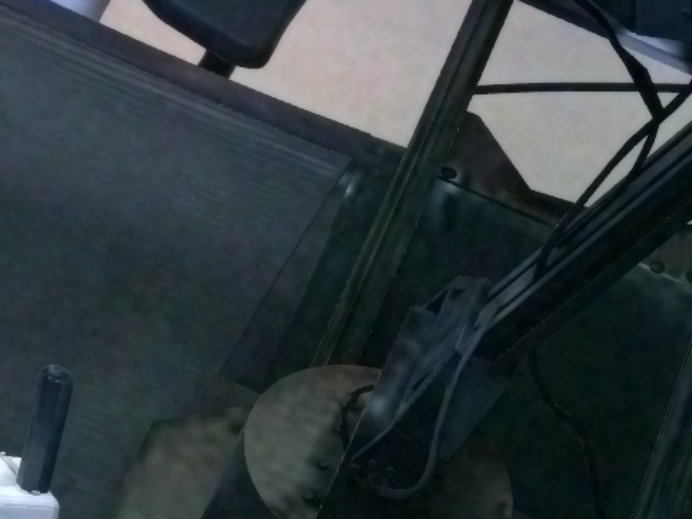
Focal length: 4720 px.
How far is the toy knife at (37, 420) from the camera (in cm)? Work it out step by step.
Actual size ≈ 5.3 cm
Opposite edges: (21, 487), (51, 364)
Apparent size = sqrt((51 - 21)^2 + (487 - 364)^2) = 127 px
Depth = focal length * actual size / apparent size = 4720 * 5.3 / 127 = 197.0 cm
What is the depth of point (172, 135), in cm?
235.5
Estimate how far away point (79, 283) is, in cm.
225.9
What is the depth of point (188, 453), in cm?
214.4
